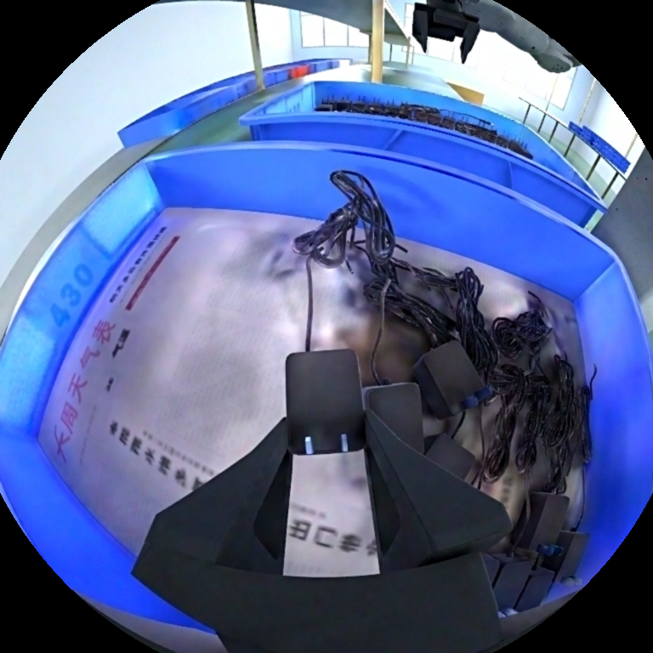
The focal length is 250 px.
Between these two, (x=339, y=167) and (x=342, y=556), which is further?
(x=339, y=167)

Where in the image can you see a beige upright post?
(376, 53)

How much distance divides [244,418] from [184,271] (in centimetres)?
16.7

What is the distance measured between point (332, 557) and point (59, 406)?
0.31 metres

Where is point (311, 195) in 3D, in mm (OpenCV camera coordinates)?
(-15, -135, 238)

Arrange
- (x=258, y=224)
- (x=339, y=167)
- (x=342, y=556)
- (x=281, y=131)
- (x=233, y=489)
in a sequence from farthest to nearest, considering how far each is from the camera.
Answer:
(x=281, y=131) > (x=258, y=224) > (x=339, y=167) > (x=342, y=556) > (x=233, y=489)

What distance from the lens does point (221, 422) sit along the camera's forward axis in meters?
0.16

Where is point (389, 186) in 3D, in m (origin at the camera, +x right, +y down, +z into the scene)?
(0.058, -0.128, 0.202)

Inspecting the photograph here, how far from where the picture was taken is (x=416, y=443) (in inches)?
5.11

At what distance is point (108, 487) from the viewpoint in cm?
13.0

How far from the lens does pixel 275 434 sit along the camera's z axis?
0.286ft

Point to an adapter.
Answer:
[316, 424]

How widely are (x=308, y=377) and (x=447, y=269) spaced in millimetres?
189

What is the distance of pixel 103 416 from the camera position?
0.16 m

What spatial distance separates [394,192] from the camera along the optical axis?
20.6cm

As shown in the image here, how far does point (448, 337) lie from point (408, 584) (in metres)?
0.18

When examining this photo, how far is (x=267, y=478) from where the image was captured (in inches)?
2.59

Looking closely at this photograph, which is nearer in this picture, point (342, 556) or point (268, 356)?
point (342, 556)

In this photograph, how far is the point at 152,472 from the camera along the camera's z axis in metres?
0.14
